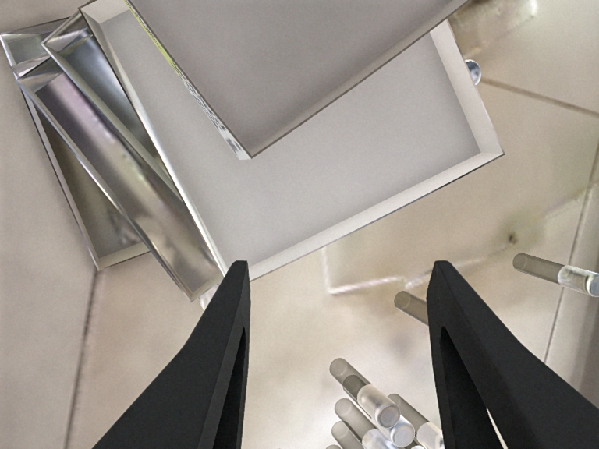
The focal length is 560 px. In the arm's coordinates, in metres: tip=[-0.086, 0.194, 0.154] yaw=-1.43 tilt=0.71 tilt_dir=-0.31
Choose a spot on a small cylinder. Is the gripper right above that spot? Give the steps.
Small cylinder: at (588, 287)
Going straight down, the gripper lands at: (209, 199)
Offset right in the picture ≈ 0.283 m
Offset up in the picture ≈ -0.079 m
Picture right, in the arm's axes = (cos(yaw), sin(yaw)) = (cos(-1.43), sin(-1.43)) = (0.140, -0.990)
Picture up, in the arm's axes = (-sin(yaw), cos(yaw)) = (0.990, 0.140)
Move = offset right × picture right + offset up × picture up = 0.283 × (0.140, -0.990) + (-0.079) × (0.990, 0.140) = (-0.039, -0.291) m
New position = tip + move = (-0.086, 0.194) + (-0.039, -0.291) = (-0.125, -0.097) m
Distance to move = √((-0.039)² + (-0.291)²) = 0.294 m
Lined up (within 0.02 m)? 0.294 ≥ 0.02, so no
